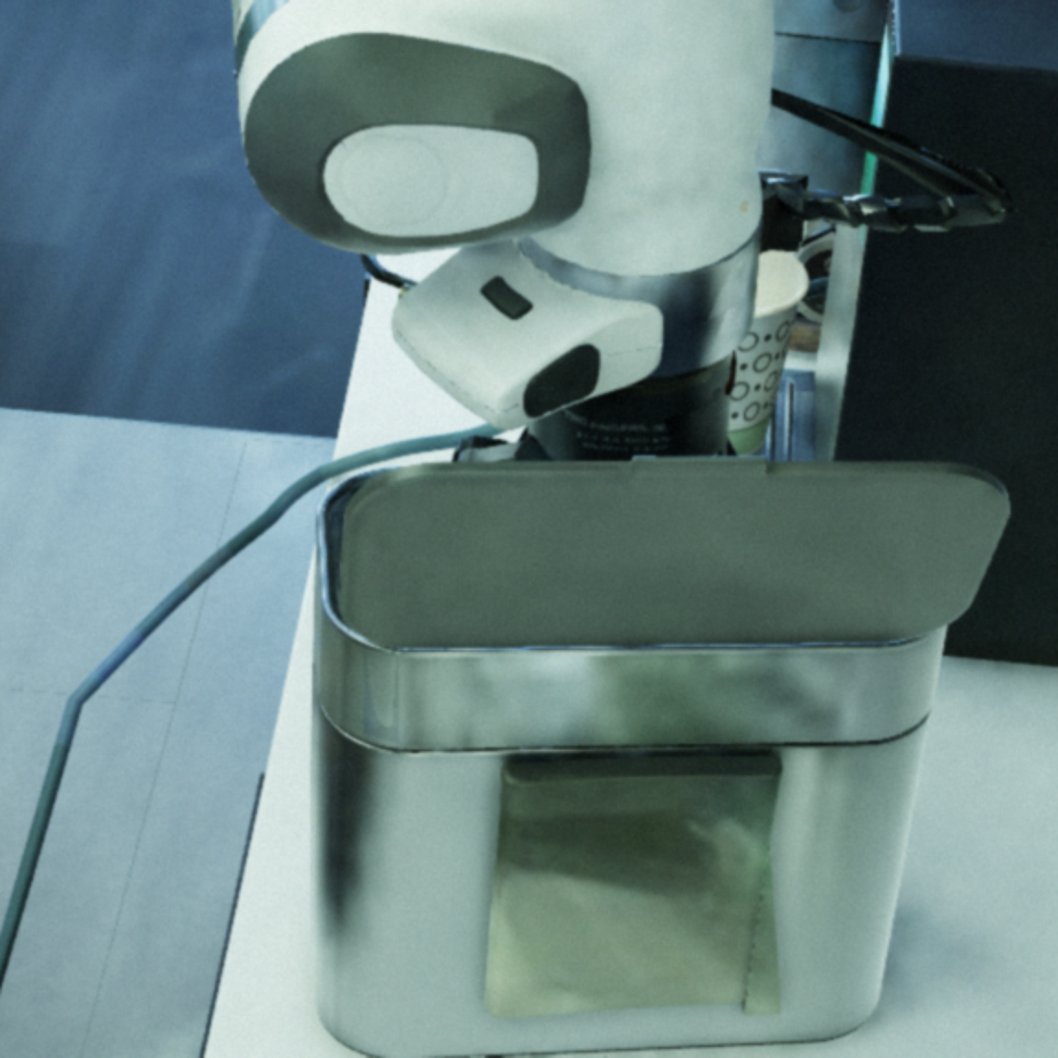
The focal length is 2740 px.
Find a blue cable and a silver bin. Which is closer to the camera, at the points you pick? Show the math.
Blue cable: pixel (67, 731), depth ~ 147.3 cm
Silver bin: pixel (731, 682), depth ~ 103.8 cm
Depths: 103.8 < 147.3
Closer: silver bin
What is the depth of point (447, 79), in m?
0.864
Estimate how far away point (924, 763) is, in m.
1.321
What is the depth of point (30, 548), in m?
2.793
